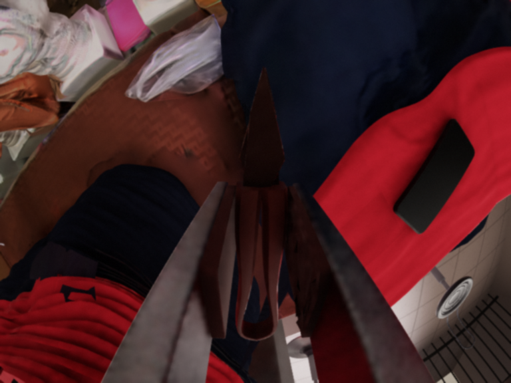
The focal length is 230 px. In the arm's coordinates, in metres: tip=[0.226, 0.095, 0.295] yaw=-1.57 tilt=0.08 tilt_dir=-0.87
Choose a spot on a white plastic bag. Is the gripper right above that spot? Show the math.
White plastic bag: at (175, 70)
Where the gripper would land: (245, 143)
Error right in the image ≈ -0.084 m
Error up in the image ≈ 0.094 m
Image right, in the arm's axes = (cos(yaw), sin(yaw)) = (cos(-1.57), sin(-1.57)) = (0.001, -1.000)
Image up, in the arm's axes = (-sin(yaw), cos(yaw)) = (1.000, 0.001)
Move = error right · image right + error up · image up = -0.084 · (0.001, -1.000) + 0.094 · (1.000, 0.001) = (0.094, 0.084) m
Goal = tip + move = (0.226, 0.095) + (0.094, 0.084) = (0.320, 0.179) m
Length of the move = √(0.094² + 0.084²) = 0.126 m
Lined up (within 0.02 m)? 0.126 ≥ 0.02, so no
